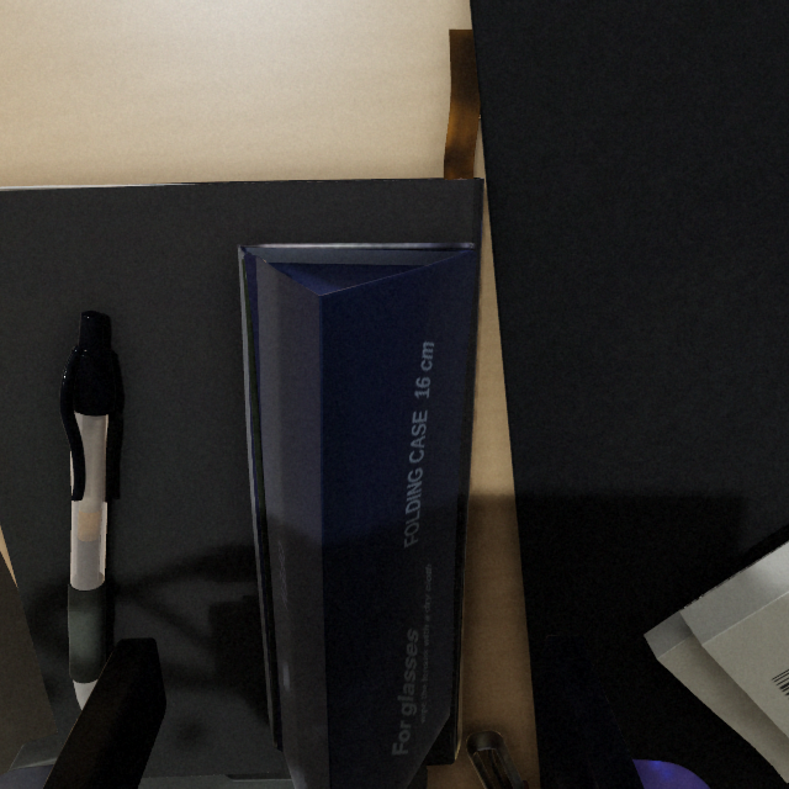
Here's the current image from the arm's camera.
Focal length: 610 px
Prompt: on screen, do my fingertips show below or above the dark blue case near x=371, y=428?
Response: The fingertips appear below the dark blue case near x=371, y=428 in the shot.

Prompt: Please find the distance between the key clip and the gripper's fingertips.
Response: 135 millimeters.

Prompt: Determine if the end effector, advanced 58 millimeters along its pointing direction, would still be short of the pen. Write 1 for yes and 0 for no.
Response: 0

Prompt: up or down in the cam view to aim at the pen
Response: It has to go up to point at the pen.

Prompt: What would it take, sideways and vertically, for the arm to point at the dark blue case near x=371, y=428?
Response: Approximately 5 millimeters to the right and 48 millimeters up.

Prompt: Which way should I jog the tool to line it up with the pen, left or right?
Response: Hmm, left.

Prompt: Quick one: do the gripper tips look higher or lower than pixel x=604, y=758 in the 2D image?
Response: In the 2D image, the gripper tips appear higher than pixel x=604, y=758.

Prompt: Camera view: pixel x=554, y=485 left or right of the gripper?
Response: My answer: right.

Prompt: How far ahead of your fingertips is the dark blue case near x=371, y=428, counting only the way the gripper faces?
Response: It's 9 millimeters.

